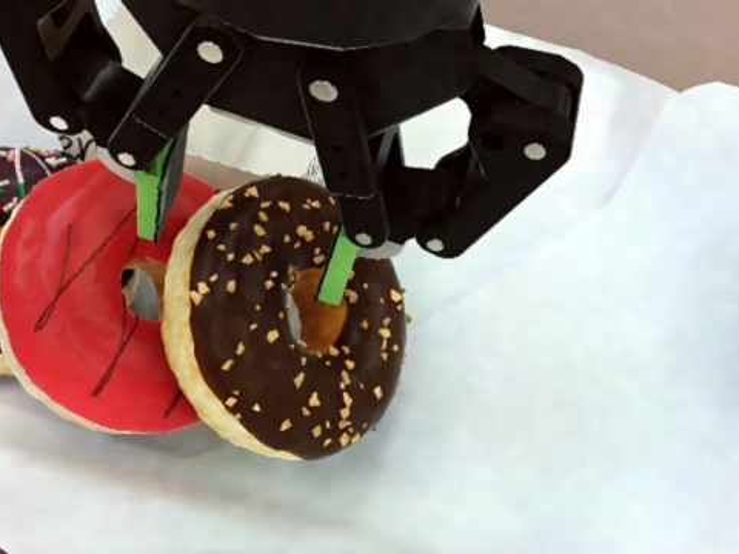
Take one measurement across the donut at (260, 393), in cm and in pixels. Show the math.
Real span ≈ 9.3 cm
Edge pixels: (189, 220), (375, 426)
Apparent span = √((375 - 189)² + (426 - 220)²) = 278 px
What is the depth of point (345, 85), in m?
0.191
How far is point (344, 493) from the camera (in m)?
0.316
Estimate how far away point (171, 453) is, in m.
0.315
